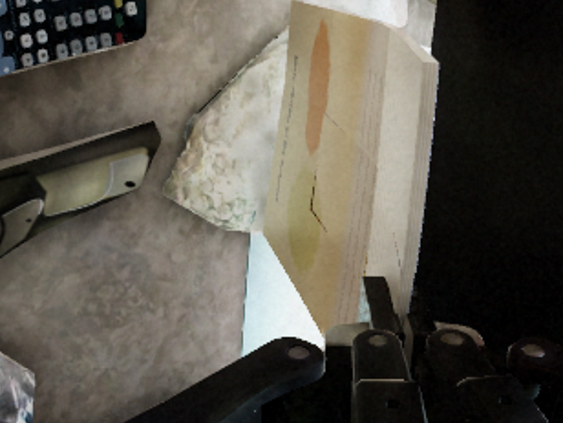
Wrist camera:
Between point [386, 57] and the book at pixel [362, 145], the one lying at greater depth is the book at pixel [362, 145].
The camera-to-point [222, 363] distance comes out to 0.44 m.
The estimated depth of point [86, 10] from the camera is 0.26 m.
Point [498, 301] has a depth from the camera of 0.34 m.
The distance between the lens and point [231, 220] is 0.39 m.
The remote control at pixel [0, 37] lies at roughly 0.23 m from the camera.
